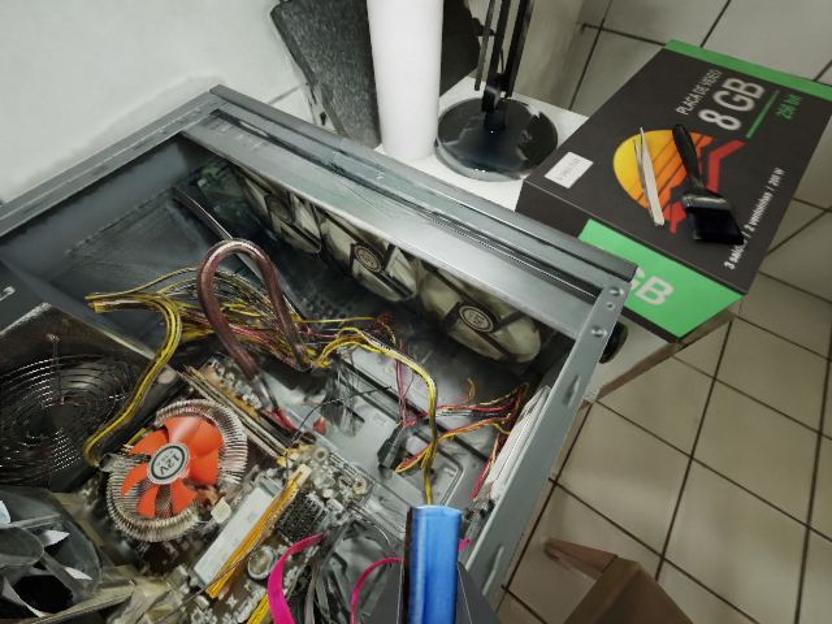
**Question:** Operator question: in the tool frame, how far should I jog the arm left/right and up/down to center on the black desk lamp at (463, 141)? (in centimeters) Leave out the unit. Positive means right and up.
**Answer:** [5.3, 27.6]

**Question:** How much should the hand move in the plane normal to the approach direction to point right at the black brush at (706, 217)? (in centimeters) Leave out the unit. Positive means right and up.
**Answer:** [20.7, 13.8]

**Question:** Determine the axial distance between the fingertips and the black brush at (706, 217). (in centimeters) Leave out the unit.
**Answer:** 15.3

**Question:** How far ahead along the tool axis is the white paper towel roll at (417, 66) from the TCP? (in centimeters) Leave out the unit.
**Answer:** 23.1

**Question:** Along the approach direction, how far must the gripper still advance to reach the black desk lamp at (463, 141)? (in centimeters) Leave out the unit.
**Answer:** 30.8

